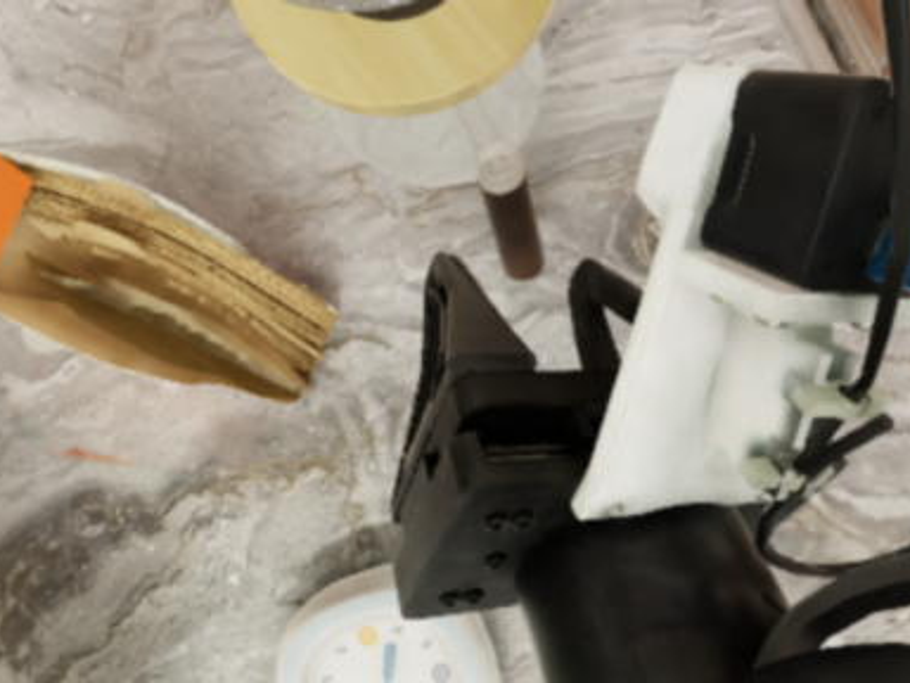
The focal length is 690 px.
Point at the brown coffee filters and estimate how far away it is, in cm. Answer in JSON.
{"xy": [122, 311], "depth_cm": 33.3}
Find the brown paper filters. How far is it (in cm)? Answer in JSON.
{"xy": [126, 273], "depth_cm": 28.9}
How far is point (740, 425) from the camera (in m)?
0.129
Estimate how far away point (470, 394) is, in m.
0.147
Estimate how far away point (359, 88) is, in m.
0.237
